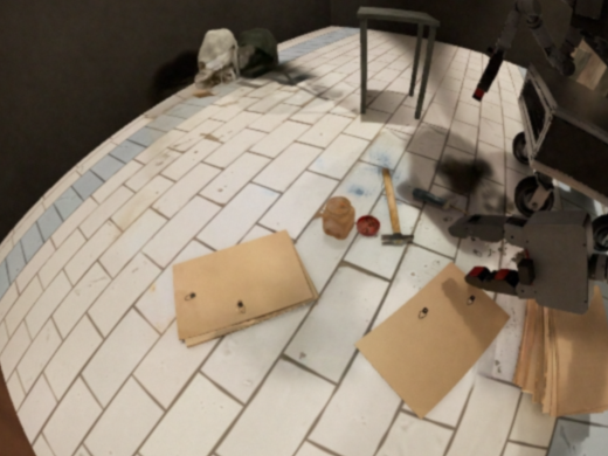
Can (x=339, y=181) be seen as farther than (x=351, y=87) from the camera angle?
No

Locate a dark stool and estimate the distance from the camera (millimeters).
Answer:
(378, 14), 760 millimeters

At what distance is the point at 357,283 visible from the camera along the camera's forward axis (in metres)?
0.624

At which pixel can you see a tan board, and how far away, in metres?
[227,295], 0.617 metres

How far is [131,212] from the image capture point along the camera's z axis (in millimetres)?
852

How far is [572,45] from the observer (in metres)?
0.523

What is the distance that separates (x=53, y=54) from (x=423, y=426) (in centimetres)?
196.4

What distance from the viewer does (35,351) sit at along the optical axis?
1.683 feet

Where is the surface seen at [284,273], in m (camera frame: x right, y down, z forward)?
(-0.046, 0.106, 0.644)

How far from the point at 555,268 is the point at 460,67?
2.002 m

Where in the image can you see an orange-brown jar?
(336, 227)

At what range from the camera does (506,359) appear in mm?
449

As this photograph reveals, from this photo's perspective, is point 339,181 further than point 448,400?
Yes

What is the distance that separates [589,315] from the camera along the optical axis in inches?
15.29

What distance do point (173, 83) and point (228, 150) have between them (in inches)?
39.25

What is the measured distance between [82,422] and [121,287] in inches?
15.98

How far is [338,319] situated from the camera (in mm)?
572

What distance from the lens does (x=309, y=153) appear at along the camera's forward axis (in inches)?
37.66

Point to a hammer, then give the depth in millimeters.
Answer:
(394, 218), 712 millimeters

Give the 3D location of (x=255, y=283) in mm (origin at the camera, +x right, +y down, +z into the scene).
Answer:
(-114, 130, 632)

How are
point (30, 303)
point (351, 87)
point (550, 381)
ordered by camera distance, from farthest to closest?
point (351, 87)
point (30, 303)
point (550, 381)
